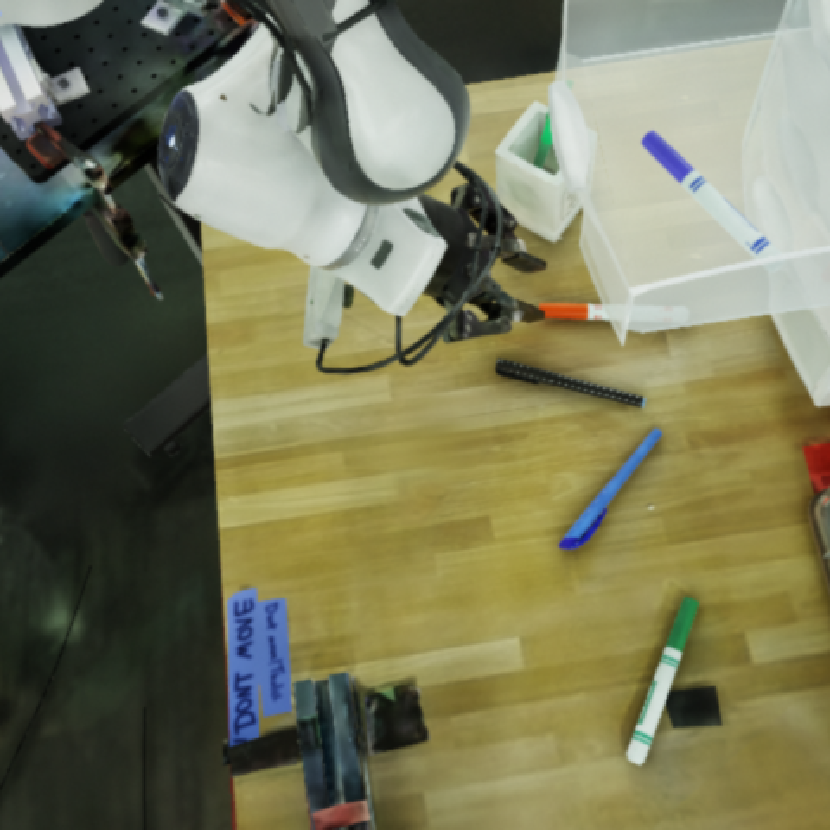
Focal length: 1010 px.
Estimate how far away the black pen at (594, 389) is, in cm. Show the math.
True size ≈ 8.5 cm
Edges: (551, 378), (644, 402)
Apparent size = √((644 − 551)² + (402 − 378)²) = 96 px
Depth = focal length × true size / apparent size = 1010 × 8.5 / 96 = 89.4 cm
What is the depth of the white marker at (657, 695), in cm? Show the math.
True size ≈ 9.4 cm
Edges: (633, 762), (675, 648)
Apparent size = √((675 − 633)² + (762 − 648)²) = 121 px
Depth = focal length × true size / apparent size = 1010 × 9.4 / 121 = 78.5 cm
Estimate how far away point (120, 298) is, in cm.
182.9
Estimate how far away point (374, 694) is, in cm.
82.4
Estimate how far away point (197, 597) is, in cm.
162.6
